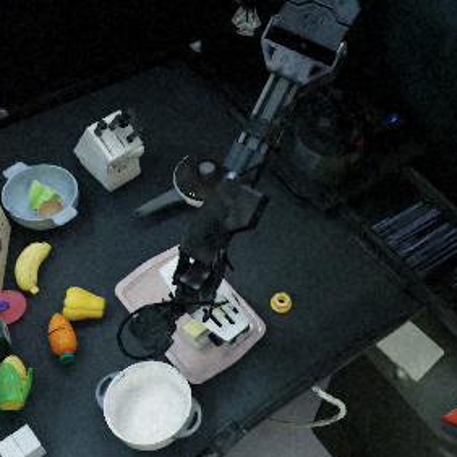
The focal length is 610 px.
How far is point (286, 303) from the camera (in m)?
0.99
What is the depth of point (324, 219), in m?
1.11
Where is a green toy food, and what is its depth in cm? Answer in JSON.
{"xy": [34, 200], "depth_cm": 103.1}
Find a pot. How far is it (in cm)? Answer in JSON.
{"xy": [158, 389], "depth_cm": 89.6}
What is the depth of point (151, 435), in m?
0.86
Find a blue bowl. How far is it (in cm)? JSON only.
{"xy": [20, 203], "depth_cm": 104.7}
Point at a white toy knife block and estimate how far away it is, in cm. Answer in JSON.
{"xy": [102, 159], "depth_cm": 102.0}
